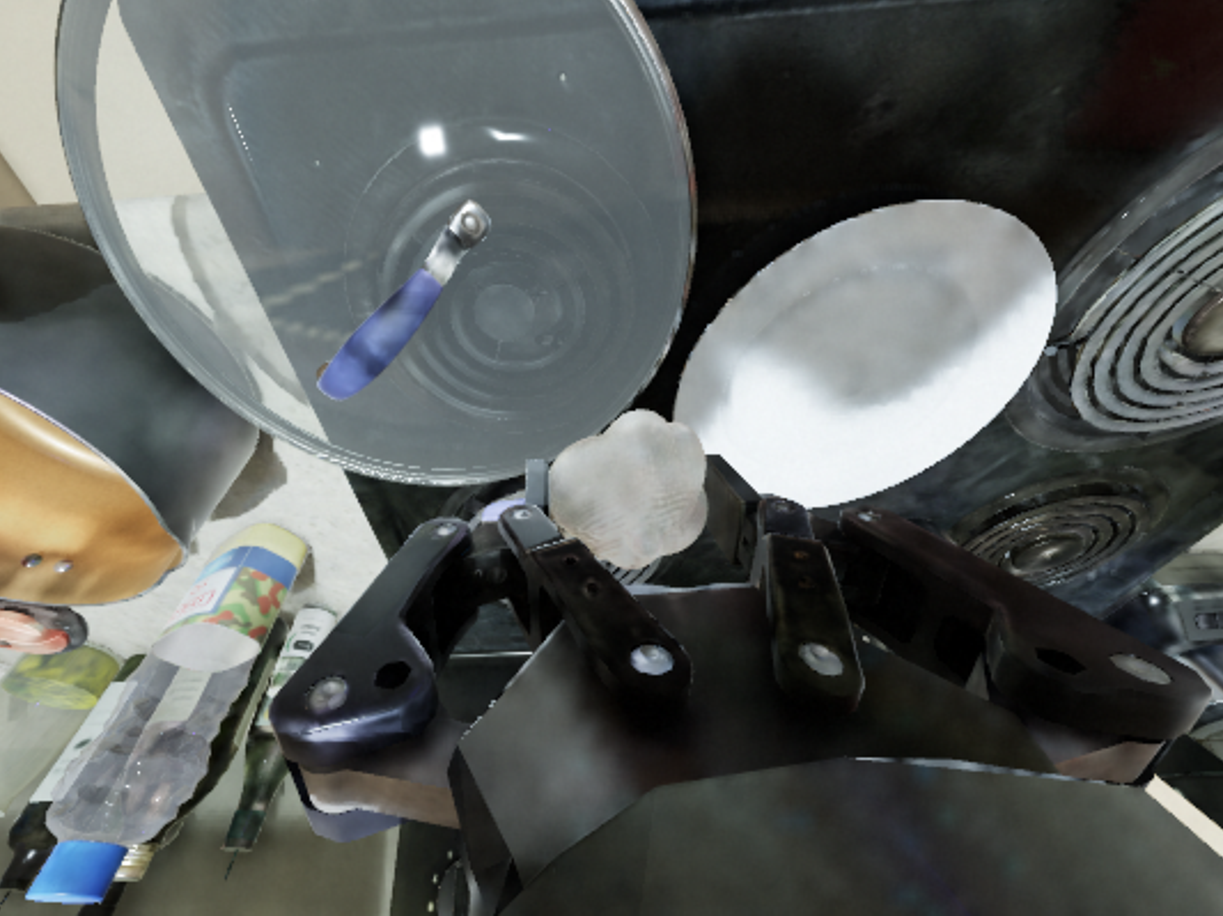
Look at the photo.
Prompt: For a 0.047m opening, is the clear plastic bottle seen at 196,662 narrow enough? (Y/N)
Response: N

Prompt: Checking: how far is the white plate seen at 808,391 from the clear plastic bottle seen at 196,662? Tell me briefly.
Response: 0.50m or so.

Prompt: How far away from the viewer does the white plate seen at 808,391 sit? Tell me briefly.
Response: That's 0.31m.

